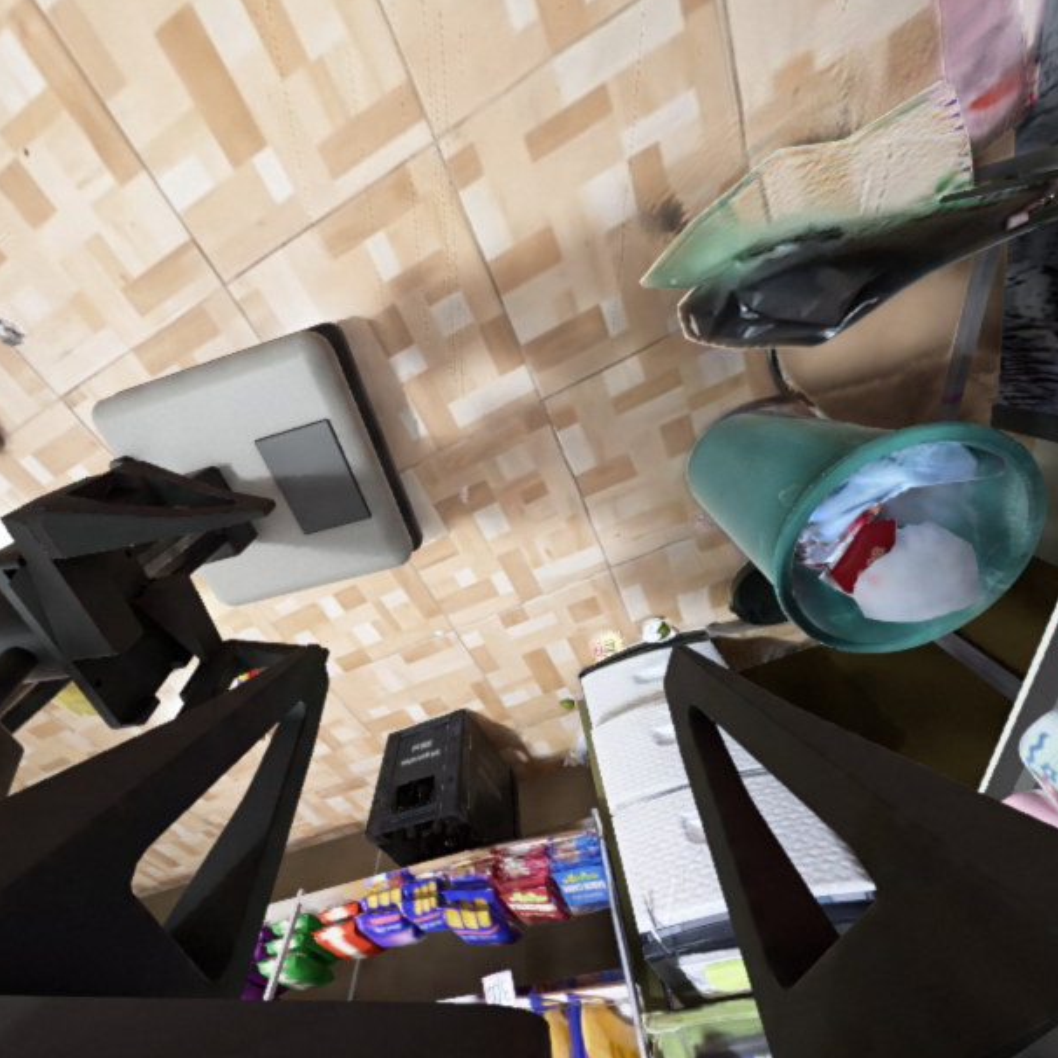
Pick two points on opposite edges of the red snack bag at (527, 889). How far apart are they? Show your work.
True span ≈ 13.4 cm
Edges: (503, 898), (556, 880)
Span in pixels = √((556 − 503)² + (898 − 880)²) = 56 px
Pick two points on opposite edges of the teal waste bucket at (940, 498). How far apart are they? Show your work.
True span ≈ 34.5 cm
Edges: (857, 652), (871, 428)
Span in pixels = √((871 − 857)² + (652 − 428)²) = 224 px
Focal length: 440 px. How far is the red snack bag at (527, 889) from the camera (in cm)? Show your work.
Distance from the camera = focal length × true span ÷ span in pixels = 440 × 13.4 ÷ 56 = 105.3 cm
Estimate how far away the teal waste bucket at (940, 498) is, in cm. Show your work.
Distance from the camera = focal length × true span ÷ span in pixels = 440 × 34.5 ÷ 224 = 67.8 cm
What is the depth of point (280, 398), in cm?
77.3
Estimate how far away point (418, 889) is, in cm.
117.1
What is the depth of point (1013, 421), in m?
0.921
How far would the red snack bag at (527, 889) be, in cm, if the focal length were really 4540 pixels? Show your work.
Distance from the camera = focal length × true span ÷ span in pixels = 4540 × 13.4 ÷ 56 = 1086.4 cm
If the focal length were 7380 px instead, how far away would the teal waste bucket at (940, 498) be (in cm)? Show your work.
Distance from the camera = focal length × true span ÷ span in pixels = 7380 × 34.5 ÷ 224 = 1136.7 cm
